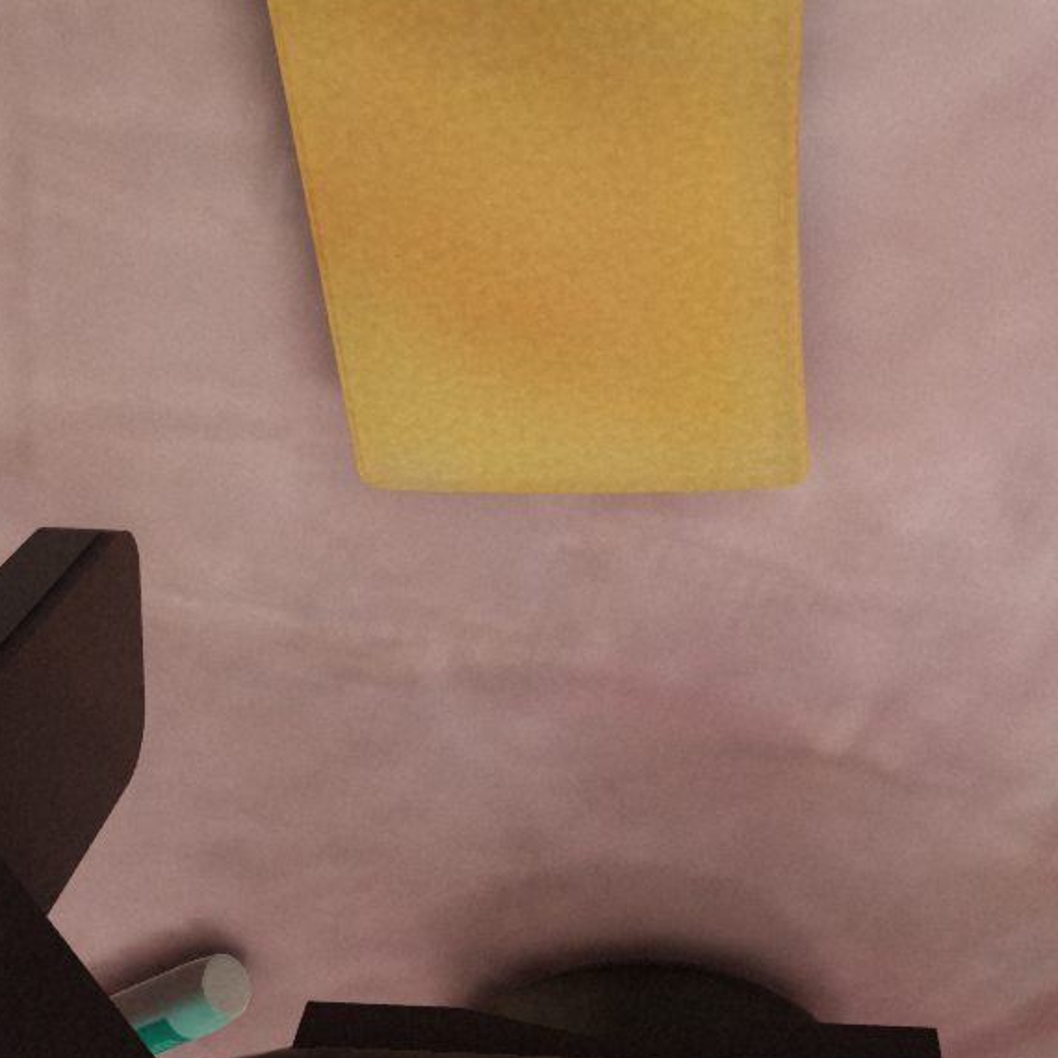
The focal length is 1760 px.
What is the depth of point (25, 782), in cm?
12.1
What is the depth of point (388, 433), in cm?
26.8
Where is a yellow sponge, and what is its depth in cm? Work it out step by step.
Location: (600, 288)
Edge pixels: (295, 145), (798, 143)
Apparent size = √((798 - 295)² + (145 - 143)²) = 503 px
Actual size ≈ 6.7 cm
Distance = focal length · actual size / apparent size = 1760 · 6.7 / 503 = 23.4 cm
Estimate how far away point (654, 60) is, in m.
0.226
